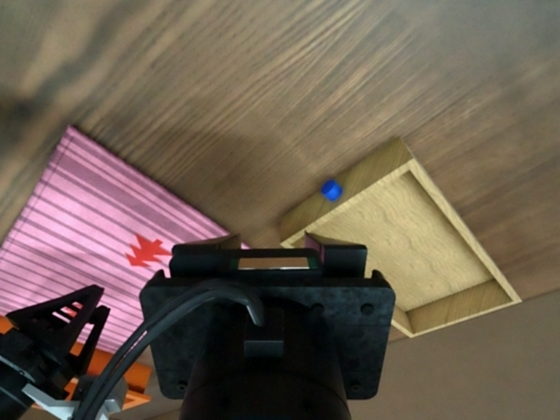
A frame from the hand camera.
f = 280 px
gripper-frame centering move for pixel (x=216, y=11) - Left 42 mm, up 160 mm
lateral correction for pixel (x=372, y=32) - Right 77 mm
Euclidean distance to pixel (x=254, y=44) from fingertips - 156 mm
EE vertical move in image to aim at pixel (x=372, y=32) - Up
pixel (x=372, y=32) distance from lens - 219 mm
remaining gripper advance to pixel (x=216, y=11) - 63 mm
